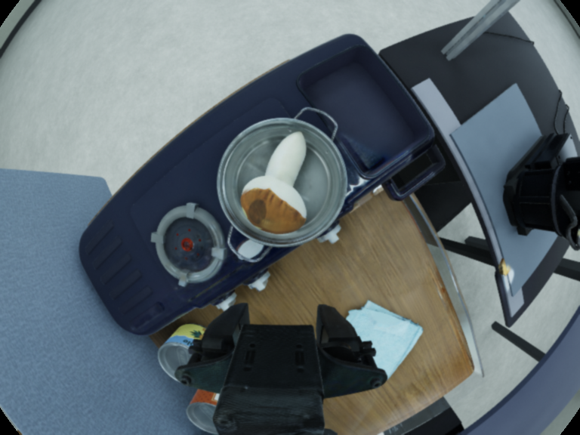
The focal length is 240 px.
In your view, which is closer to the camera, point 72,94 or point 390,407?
point 390,407

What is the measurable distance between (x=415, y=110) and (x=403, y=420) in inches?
19.61

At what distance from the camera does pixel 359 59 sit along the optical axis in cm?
23.5

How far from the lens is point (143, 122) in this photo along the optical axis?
942 mm

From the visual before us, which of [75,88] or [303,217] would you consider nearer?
[303,217]

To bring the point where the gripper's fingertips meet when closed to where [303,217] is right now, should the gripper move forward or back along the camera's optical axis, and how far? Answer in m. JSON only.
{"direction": "forward", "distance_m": 0.021}

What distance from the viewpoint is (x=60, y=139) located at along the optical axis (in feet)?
3.150

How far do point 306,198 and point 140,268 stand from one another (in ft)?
0.672

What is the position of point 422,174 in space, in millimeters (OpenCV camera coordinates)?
(140, -45, 224)

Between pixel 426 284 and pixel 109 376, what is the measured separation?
1.390 ft

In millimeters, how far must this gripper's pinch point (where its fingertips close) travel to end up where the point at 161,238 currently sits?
151

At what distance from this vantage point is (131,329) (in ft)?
0.797

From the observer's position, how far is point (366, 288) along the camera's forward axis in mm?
275

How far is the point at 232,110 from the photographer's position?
221mm

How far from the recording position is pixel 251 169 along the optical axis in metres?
0.208

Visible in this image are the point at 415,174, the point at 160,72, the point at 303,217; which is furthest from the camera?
the point at 160,72

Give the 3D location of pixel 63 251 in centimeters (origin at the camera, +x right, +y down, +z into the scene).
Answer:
(-31.7, 4.8, 22.6)

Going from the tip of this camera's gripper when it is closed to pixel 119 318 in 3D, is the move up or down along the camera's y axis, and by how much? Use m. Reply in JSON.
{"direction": "down", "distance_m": 0.065}

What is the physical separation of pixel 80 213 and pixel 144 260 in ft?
0.655

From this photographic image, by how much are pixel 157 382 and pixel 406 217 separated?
40.7 centimetres

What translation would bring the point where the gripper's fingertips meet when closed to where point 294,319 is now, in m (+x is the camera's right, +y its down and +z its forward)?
(0.011, 0.057, 0.123)

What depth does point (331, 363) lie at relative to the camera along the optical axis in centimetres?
8.8

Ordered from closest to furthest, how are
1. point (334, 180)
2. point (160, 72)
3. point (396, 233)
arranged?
point (334, 180) < point (396, 233) < point (160, 72)

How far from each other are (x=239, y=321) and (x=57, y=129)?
1.821 m

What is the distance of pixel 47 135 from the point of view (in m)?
0.962

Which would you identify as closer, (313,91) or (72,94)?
(313,91)

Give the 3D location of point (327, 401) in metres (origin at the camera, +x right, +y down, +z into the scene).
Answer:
(0.057, 0.283, 0.289)
